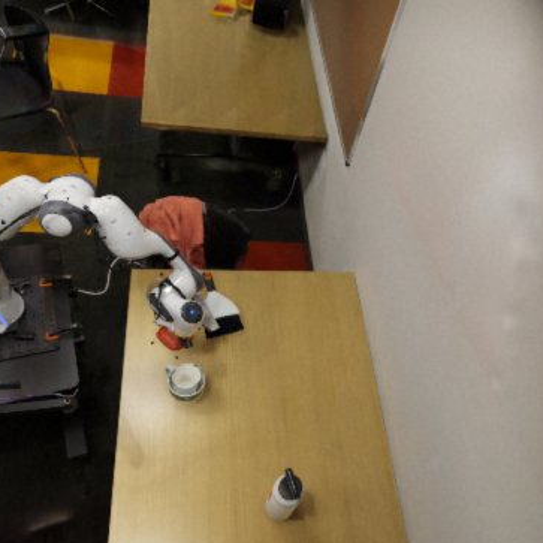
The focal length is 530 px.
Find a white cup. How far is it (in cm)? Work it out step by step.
Location: (192, 374)
Endpoints: (186, 364), (186, 394)
Size in the image = 394 - 364 = 30 px
Physical size ≈ 9.9 cm
Distance from the camera = focal length × physical size / size in the image = 530 × 9.9 / 30 = 174.9 cm
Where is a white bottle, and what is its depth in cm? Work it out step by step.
Location: (284, 510)
Endpoints: (270, 492), (296, 505)
Size in the image = √((296 - 270)² + (505 - 492)²) = 29 px
Physical size ≈ 8.7 cm
Distance from the camera = focal length × physical size / size in the image = 530 × 8.7 / 29 = 159.0 cm
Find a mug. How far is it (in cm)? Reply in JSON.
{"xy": [201, 383], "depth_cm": 183.4}
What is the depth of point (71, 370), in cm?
172.4
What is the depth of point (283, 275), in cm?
220.1
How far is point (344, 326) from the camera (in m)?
2.132
